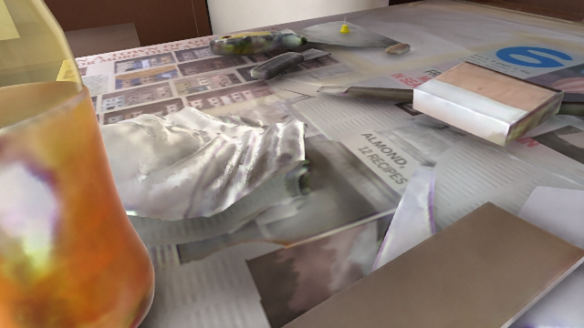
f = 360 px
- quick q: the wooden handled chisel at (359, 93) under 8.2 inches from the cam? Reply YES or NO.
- NO
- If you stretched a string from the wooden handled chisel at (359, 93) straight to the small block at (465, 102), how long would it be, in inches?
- roughly 3.6 inches
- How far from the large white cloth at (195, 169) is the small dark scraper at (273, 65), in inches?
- roughly 8.2 inches
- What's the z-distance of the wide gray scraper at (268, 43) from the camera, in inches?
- roughly 16.9 inches
